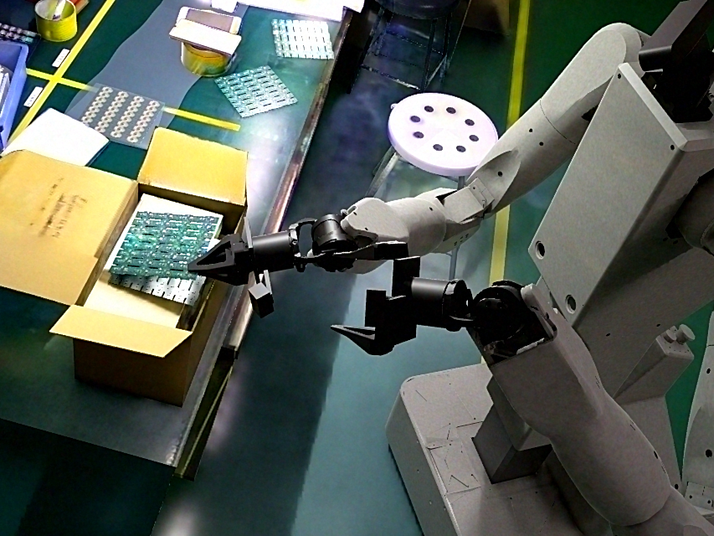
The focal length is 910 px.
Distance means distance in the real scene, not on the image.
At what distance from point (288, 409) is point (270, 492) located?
0.777ft

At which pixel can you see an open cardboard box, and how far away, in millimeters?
(60, 252), 1358 millimeters

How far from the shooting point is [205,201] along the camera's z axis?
4.872ft

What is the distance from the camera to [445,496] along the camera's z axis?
203.9 centimetres

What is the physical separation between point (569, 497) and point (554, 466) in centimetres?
7.7

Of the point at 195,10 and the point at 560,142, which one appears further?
the point at 195,10

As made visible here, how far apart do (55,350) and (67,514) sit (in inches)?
11.33

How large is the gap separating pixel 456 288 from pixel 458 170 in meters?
1.426

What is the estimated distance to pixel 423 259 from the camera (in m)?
2.804

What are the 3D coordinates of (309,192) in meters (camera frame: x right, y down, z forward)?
(-0.152, -0.241, 2.901)

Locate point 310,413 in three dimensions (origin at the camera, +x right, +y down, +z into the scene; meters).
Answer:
(-0.120, 0.380, 2.387)

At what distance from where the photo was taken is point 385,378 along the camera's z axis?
2498 millimetres

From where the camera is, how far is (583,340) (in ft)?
5.182

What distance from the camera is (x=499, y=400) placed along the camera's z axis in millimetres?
1951

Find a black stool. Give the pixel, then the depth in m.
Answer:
(439, 8), 2.915 m

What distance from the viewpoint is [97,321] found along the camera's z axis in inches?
50.26

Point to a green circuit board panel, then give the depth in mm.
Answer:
(153,247), 1385 mm

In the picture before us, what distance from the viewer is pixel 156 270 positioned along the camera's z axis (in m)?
1.351

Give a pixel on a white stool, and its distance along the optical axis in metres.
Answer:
[418,120], 2.555 metres

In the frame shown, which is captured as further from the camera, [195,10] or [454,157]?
[454,157]

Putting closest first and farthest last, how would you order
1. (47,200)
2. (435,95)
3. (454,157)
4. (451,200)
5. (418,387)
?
(47,200), (451,200), (418,387), (454,157), (435,95)
